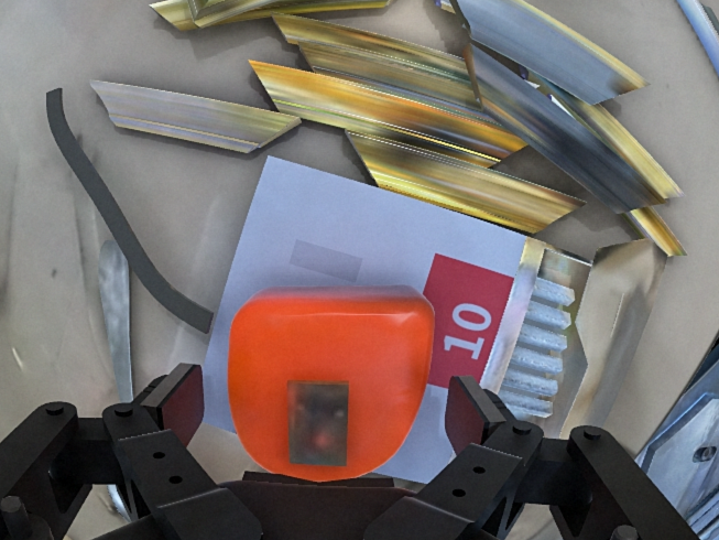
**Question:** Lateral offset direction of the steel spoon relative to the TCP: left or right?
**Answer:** left

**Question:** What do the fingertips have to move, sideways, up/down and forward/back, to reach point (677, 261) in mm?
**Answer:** right 204mm; up 37mm; forward 57mm

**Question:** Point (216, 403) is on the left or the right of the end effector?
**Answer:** left

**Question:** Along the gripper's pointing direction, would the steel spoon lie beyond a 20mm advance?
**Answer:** yes

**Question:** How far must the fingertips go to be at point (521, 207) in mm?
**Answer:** 121mm

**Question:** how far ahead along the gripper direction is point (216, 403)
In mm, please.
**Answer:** 27mm

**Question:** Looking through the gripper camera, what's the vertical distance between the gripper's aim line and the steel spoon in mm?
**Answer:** up 7mm

